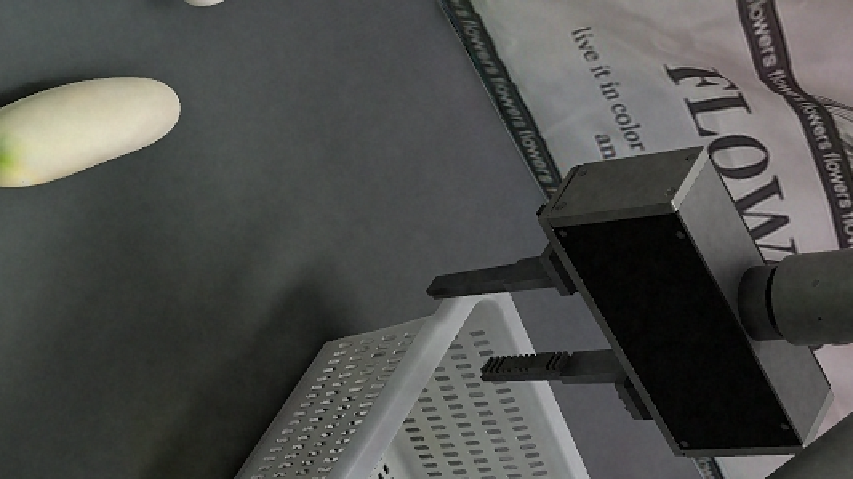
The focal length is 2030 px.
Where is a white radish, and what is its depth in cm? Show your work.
Position in the image: (26, 151)
Edge pixels: (18, 101), (56, 179)
Span in the image = √((56 - 18)² + (179 - 101)²) = 87 px
Real span ≈ 4.1 cm
Depth = focal length · real span / span in the image = 2030 · 4.1 / 87 = 95.7 cm
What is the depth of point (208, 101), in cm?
109.5
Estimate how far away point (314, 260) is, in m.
1.177
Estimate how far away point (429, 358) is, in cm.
108.1
